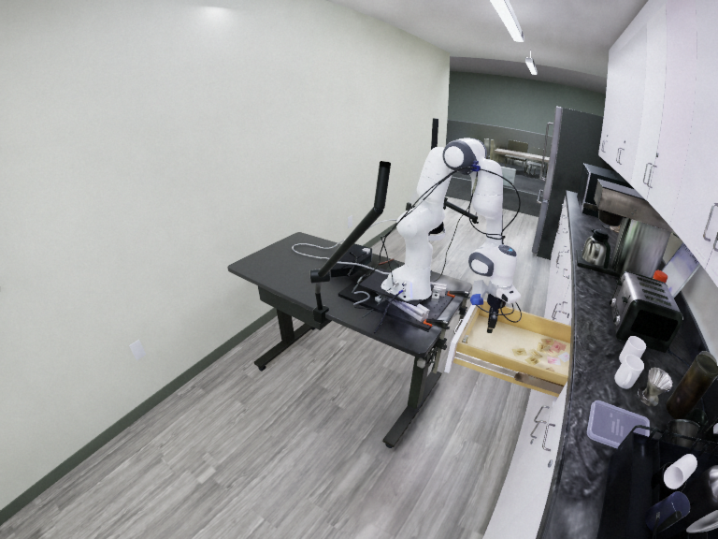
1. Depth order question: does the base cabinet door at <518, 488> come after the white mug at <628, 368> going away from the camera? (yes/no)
yes
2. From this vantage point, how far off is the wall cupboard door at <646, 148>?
Maybe 3.8 feet.
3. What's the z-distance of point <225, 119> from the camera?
I'd say 5.6 feet.
